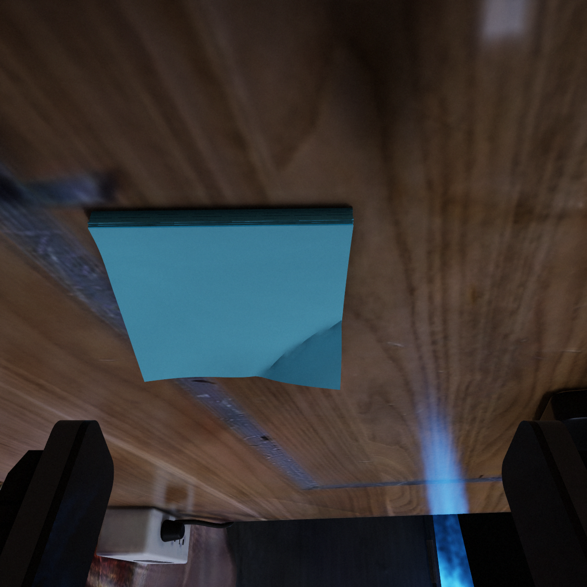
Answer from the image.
From the camera's viewpoint, the farther of the spot at (74,517) and the white power outlet box seen at (147,537) is the white power outlet box seen at (147,537).
The spot at (562,462) has a depth from the camera of 10 cm.
Looking at the spot at (220,429) and the spot at (413,514), what sits nearer the lens is the spot at (220,429).
The photo places the spot at (552,446) at a depth of 10 cm.
Between the spot at (169,323) and the spot at (415,166), the more distant from the lens is the spot at (169,323).
The actual distance between the white power outlet box seen at (147,537) and the spot at (552,446) is close to 60 cm.
